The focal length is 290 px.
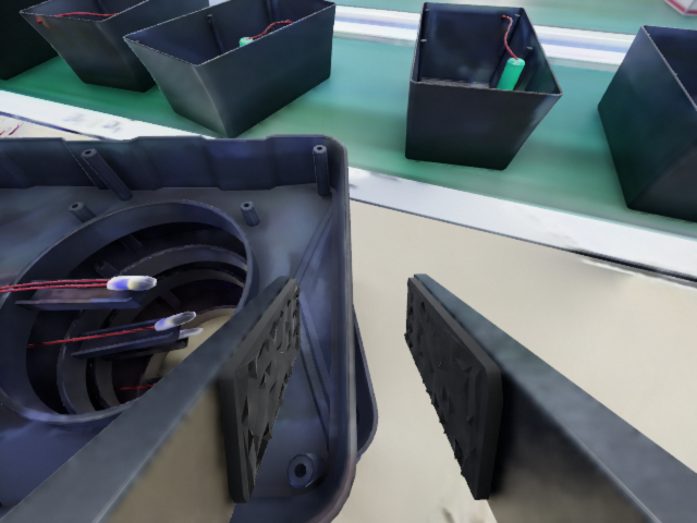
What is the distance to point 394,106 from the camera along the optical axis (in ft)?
1.53

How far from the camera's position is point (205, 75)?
33.0 centimetres

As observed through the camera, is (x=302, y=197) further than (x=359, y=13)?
No

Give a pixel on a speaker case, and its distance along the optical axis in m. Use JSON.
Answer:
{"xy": [209, 77], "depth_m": 0.335}

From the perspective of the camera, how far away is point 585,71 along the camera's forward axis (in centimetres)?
53.5

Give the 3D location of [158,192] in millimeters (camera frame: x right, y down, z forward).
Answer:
(-115, -42, 173)

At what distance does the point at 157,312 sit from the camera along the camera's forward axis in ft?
0.81

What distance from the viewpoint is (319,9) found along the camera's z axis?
0.46m

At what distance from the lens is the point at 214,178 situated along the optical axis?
0.17 m

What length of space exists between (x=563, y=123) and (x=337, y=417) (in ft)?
1.78

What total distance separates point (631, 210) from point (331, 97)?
44.8 cm

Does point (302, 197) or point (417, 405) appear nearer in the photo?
point (302, 197)

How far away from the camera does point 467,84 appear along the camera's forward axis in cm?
50.2

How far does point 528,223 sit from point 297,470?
333 millimetres

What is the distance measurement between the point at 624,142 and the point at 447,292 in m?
0.47

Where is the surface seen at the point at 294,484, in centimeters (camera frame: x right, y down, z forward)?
(-1.3, 5.5, 7.0)

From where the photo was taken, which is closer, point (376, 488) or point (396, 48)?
point (376, 488)

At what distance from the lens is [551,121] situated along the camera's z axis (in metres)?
0.44
